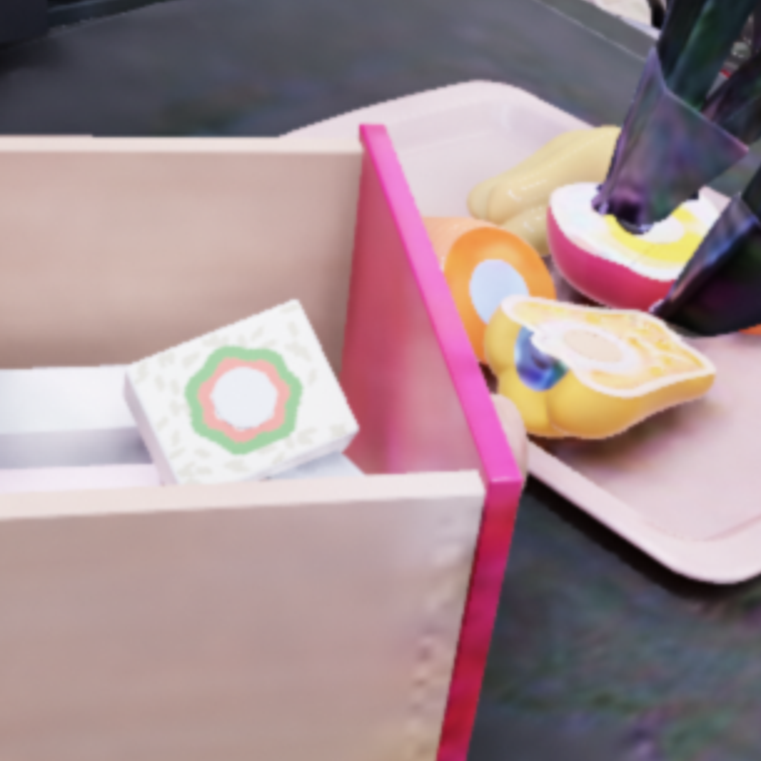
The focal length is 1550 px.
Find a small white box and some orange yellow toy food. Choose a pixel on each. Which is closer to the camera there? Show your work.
Small white box: pixel (248, 380), depth ≈ 29.6 cm
Orange yellow toy food: pixel (585, 350), depth ≈ 39.0 cm
Compare the depths: 29.6 < 39.0
Closer to the camera: small white box
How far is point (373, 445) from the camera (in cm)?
32.0
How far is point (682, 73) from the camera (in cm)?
29.2
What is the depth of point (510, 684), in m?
0.337
